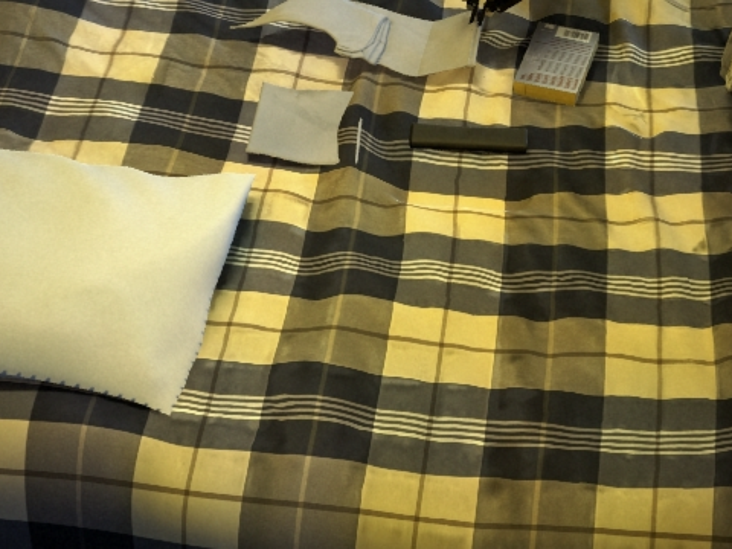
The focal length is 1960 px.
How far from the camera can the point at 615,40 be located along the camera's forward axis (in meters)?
3.32

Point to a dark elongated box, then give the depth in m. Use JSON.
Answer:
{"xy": [494, 136], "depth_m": 3.093}

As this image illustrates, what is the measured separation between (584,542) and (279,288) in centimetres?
61.2

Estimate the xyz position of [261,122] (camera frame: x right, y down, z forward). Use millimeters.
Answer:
(-167, -243, 3130)

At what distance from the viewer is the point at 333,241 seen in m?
2.91

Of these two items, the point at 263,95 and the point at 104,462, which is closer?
the point at 104,462

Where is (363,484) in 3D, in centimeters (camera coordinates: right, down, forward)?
(-0.3, 27.5, 256.8)

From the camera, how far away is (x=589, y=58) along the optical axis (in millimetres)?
3235

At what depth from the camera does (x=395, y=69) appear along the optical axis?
3.22 metres

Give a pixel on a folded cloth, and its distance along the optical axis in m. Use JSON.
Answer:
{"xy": [302, 118], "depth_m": 3.152}

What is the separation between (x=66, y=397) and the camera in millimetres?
2653

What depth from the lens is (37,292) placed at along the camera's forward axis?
270.0 cm

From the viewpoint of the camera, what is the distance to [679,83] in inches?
127.56

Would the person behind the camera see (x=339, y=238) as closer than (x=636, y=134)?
Yes

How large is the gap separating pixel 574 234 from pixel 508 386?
0.34m

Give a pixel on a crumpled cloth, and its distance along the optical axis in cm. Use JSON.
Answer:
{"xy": [368, 23], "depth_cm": 327.9}

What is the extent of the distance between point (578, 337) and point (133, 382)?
2.046ft

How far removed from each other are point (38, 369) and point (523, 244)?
2.443 ft

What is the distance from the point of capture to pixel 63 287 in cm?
270.2

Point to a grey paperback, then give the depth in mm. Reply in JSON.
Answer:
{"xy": [554, 81], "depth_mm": 3189}
